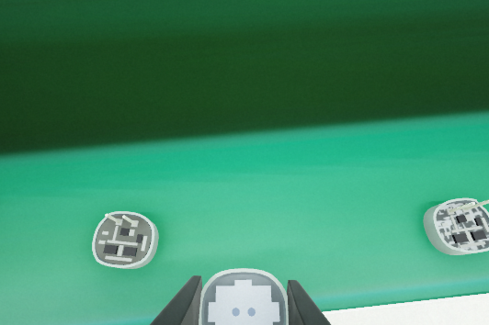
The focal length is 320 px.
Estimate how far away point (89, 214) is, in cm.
16.4
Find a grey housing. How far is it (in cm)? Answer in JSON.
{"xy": [233, 308], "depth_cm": 10.2}
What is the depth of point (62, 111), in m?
0.188
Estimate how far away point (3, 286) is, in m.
0.150
